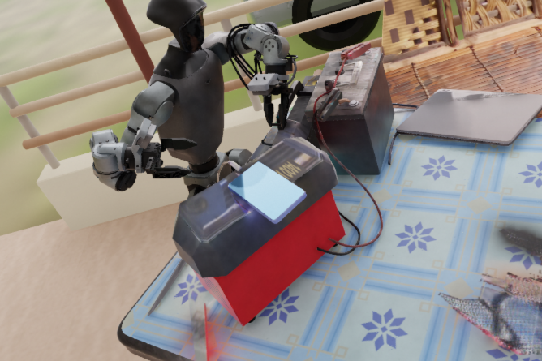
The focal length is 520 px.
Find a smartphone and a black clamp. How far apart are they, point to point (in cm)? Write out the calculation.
Smartphone: pixel (279, 190), depth ~ 95.0 cm
Black clamp: pixel (329, 105), depth ~ 115.1 cm
Difference across the image ~ 19.5 cm
Depth difference = 115.1 - 95.0 = 20.1 cm
Straight-line distance = sqrt(difference across the image**2 + depth difference**2) = sqrt(19.5**2 + 20.1**2) = 28.0 cm
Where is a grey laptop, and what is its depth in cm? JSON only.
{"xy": [464, 125], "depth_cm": 130.1}
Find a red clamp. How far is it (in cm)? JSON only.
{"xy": [354, 50], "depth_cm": 125.5}
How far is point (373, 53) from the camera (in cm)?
130.7
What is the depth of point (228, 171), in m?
1.582
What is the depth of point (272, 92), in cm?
116.7
